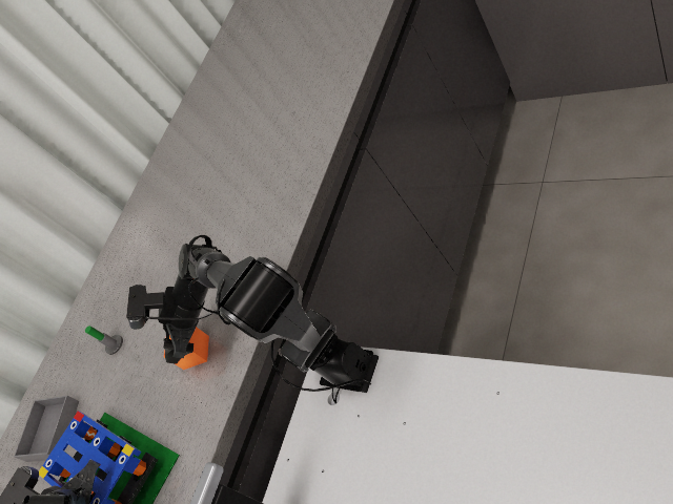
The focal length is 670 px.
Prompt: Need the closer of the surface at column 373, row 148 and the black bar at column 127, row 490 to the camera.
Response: black bar at column 127, row 490

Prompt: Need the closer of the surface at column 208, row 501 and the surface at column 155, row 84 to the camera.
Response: surface at column 208, row 501

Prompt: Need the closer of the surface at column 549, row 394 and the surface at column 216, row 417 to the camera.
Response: surface at column 549, row 394

